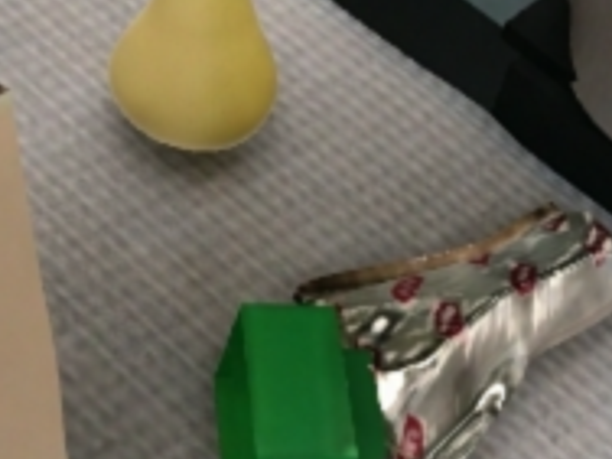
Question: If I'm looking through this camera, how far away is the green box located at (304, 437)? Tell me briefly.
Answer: Close to 43.2 cm.

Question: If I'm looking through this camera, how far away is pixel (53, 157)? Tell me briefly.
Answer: Close to 56.2 cm.

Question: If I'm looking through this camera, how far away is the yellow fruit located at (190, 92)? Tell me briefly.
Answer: Close to 52.2 cm.

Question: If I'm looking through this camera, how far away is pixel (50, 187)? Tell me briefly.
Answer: Close to 55.3 cm.

